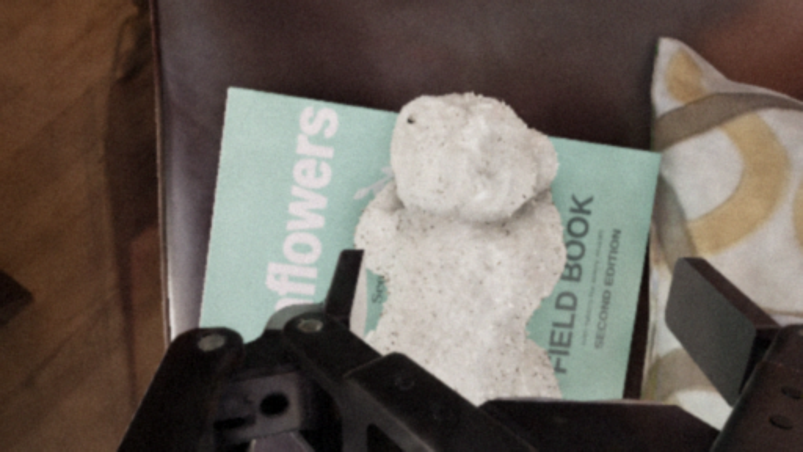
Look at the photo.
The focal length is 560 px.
Which way, and how far, should the hand shift sideways to be centered on the spot at (436, 366) (centimeters)? No need to be exact.
Left: 2 cm
How far ahead along the tool axis is the spot at (466, 2) from the TCP (centimeters)? No need to be exact.
21 cm
What left/right and up/down correction puts the spot at (585, 313) dead ahead of the jaws (centimeters)? No need to be exact.
Right: 7 cm, down: 9 cm
how far in front of the tool tip is the spot at (585, 313), along the approach
In centimeters, please. No need to be exact.
13 cm
Check the wrist cam and decide if the hand goes up or down to aim at the spot at (466, 2).
Up
